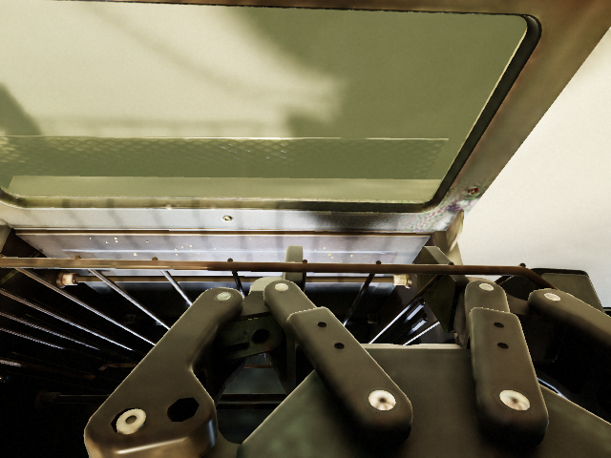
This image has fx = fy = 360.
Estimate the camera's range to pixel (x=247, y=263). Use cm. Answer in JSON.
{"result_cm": 13}
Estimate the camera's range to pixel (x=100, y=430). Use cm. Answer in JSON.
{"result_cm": 7}
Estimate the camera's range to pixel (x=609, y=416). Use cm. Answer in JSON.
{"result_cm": 10}
